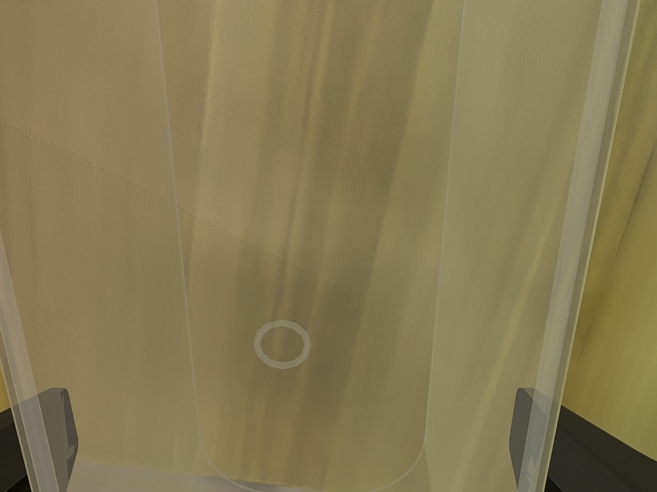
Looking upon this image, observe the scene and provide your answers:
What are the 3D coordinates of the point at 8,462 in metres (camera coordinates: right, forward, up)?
(-0.048, 0.097, -0.032)

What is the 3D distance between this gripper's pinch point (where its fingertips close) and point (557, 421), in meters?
0.047

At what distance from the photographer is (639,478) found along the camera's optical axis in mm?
78

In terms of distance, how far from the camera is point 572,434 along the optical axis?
0.093 metres

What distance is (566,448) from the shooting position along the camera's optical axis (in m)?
0.094

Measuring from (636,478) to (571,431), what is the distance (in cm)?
1.6

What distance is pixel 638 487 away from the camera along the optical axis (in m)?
0.076

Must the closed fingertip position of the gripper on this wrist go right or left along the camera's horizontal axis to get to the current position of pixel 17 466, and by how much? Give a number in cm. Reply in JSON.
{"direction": "left", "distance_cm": 4.1}

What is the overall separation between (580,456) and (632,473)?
0.010 meters

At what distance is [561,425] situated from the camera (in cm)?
9.7

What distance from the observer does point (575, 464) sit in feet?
0.300

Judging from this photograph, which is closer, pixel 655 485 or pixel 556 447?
pixel 655 485

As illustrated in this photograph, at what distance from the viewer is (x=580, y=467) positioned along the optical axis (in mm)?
90

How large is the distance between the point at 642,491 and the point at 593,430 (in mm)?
20

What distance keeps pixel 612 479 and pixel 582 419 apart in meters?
0.019

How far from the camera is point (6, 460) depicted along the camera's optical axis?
9.6 cm

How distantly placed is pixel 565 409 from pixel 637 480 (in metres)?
0.026

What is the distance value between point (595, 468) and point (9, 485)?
8.4cm

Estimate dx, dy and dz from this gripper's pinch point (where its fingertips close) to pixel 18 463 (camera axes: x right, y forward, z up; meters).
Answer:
(-0.041, -0.021, -0.002)

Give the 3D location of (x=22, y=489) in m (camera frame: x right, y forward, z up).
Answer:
(-0.051, 0.108, -0.040)

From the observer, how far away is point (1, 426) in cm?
9.7

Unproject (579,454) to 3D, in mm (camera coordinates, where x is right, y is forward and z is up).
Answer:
(35, 90, -29)

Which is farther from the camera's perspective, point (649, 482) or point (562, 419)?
point (562, 419)

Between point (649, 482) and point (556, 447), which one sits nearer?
point (649, 482)
